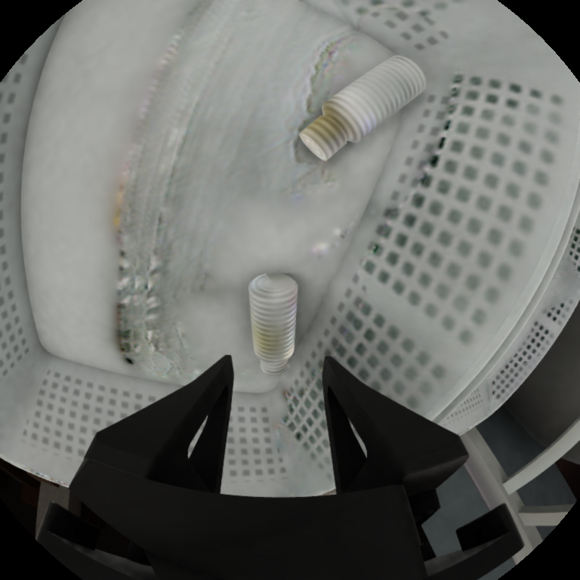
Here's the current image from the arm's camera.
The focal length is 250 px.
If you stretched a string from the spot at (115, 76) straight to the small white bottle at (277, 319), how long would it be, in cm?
That's roughly 16.6 centimetres.
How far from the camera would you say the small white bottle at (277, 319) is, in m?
Its depth is about 0.139 metres.
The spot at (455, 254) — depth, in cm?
Approximately 10.0 centimetres.
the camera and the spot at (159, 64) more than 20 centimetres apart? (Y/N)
N.
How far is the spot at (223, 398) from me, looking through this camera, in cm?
Close to 9.8 centimetres.
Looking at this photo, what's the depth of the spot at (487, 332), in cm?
About 8.6 centimetres from the camera.
